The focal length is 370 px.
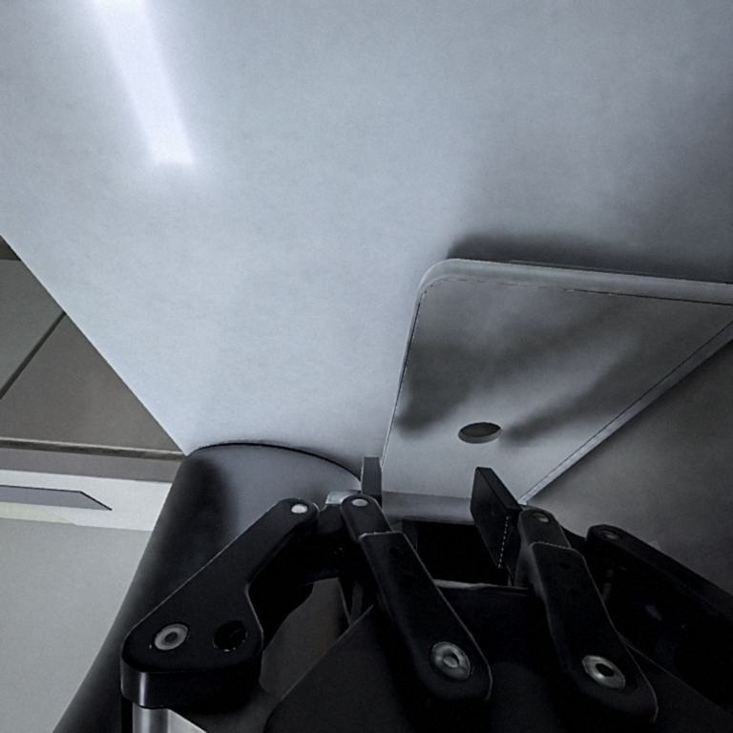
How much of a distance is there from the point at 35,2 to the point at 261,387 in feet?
0.485

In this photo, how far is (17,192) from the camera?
0.377 feet

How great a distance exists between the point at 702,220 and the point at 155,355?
215 mm

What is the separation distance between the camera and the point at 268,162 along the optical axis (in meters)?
0.103

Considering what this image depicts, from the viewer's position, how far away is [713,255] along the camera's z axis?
0.117 metres

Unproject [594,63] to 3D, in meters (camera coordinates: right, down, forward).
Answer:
(0.050, -0.067, 0.081)

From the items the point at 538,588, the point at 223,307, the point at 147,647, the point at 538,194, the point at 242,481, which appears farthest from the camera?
the point at 242,481

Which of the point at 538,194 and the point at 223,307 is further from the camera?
the point at 223,307

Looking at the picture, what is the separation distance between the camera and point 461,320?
11.4 centimetres

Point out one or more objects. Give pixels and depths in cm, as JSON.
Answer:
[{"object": "drip tray", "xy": [531, 271], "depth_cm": 10.4}]

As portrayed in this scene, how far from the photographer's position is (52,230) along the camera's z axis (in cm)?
12.5

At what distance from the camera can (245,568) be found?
8.2 cm

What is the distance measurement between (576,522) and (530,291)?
0.142m

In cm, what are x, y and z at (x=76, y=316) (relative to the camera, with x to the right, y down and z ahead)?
(-12.5, -2.2, 16.0)

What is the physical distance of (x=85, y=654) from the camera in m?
0.923

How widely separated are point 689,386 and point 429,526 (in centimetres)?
27.7

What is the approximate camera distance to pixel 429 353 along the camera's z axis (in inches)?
5.02

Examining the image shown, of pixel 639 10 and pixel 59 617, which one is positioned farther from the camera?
pixel 59 617
